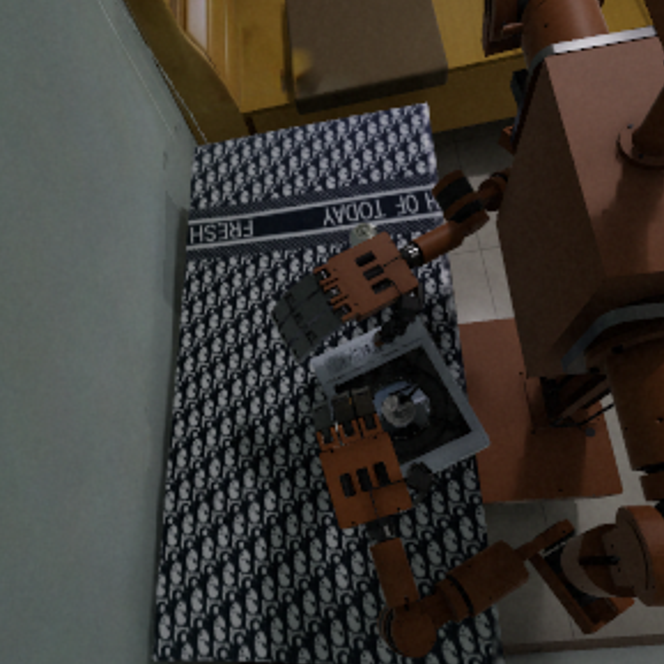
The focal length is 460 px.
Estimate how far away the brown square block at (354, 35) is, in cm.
158.0
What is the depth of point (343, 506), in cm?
70.4
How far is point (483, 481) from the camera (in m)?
1.349
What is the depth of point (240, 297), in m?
1.184
